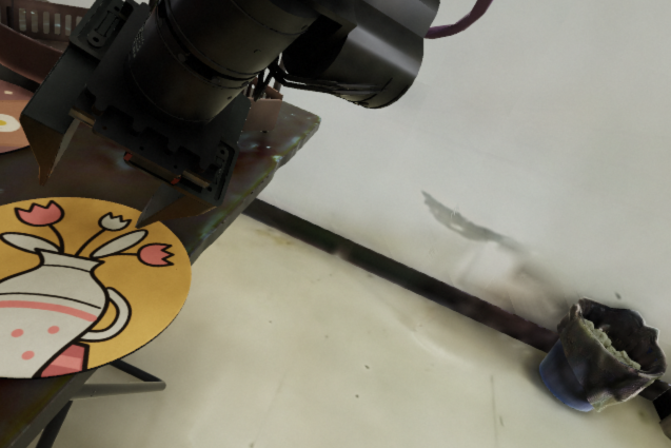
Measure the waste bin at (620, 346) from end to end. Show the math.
Physical size ~ 35.2 cm
Opposite edges: (584, 411), (628, 308)
Apparent size = sqrt((628 - 584)**2 + (411 - 308)**2) = 112 px
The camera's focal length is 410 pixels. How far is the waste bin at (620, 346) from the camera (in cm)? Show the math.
Depth = focal length * physical size / apparent size = 410 * 35.2 / 112 = 128.9 cm
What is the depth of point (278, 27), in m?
0.17
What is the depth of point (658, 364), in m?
1.17
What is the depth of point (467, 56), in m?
1.12
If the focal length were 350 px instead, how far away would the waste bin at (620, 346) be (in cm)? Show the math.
Depth = focal length * physical size / apparent size = 350 * 35.2 / 112 = 110.0 cm
